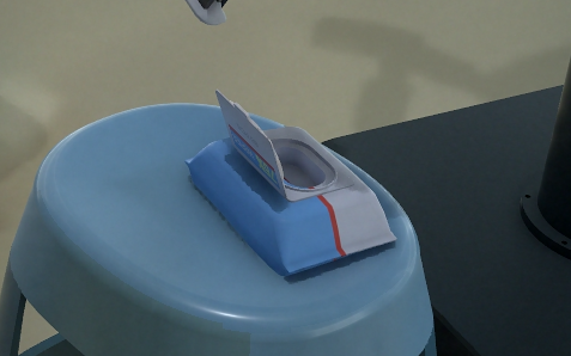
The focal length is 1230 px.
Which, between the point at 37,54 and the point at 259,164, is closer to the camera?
the point at 259,164

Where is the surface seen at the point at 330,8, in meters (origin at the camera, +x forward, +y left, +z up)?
(2.330, -0.086, 0.322)

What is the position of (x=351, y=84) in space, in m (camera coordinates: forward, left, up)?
(2.089, -0.112, 0.160)

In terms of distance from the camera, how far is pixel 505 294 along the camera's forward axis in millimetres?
1230

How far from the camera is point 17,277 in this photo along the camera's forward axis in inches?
39.72

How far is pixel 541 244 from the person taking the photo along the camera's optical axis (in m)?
1.308

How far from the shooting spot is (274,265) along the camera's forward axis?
0.918m

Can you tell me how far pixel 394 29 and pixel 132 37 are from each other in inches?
19.16

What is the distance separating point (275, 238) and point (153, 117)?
0.750ft

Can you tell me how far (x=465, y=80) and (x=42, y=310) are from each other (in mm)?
1292

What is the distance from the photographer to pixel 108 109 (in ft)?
6.417

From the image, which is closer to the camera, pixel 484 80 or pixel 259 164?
pixel 259 164

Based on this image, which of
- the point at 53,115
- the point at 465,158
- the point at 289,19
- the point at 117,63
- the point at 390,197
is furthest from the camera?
the point at 289,19

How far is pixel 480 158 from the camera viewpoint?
56.83 inches

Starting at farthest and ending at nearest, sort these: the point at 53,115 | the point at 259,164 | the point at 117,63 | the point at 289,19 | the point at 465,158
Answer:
the point at 289,19 → the point at 117,63 → the point at 53,115 → the point at 465,158 → the point at 259,164

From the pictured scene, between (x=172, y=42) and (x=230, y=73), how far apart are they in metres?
0.144

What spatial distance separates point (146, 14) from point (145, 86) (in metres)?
0.266

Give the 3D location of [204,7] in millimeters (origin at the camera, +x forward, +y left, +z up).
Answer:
(930, 62, 129)

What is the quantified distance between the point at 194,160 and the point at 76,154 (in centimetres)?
10.3

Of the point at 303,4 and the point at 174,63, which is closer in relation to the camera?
the point at 174,63

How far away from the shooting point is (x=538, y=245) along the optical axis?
1.305 m

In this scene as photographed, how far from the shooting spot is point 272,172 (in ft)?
3.002

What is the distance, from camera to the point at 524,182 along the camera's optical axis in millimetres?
1408
